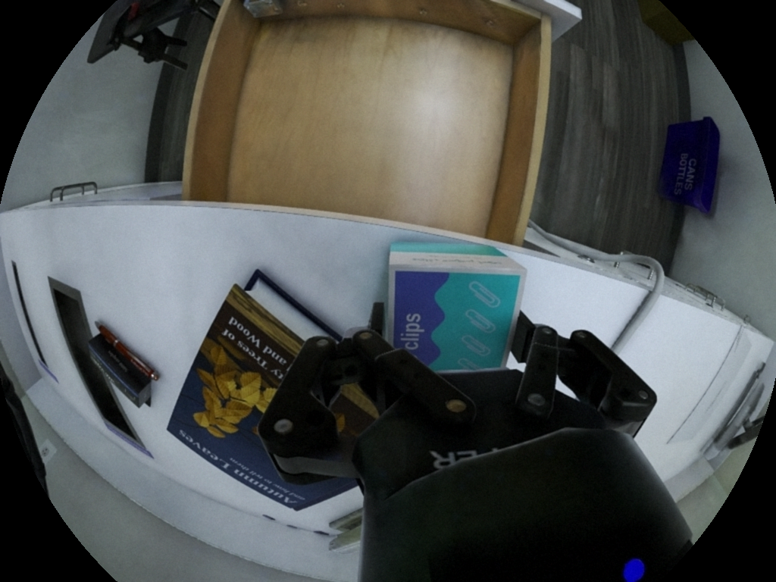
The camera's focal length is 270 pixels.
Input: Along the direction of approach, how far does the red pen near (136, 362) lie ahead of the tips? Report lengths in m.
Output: 0.015m
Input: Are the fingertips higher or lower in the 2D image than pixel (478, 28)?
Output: Lower
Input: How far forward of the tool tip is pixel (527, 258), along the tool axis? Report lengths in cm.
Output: 2.5cm
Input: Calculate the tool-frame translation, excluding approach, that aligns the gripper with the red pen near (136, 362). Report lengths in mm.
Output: Left: 339mm / down: 89mm
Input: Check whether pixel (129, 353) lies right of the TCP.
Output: No
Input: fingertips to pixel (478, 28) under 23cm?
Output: No
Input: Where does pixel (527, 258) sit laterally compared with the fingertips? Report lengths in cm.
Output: Right: 6.7cm
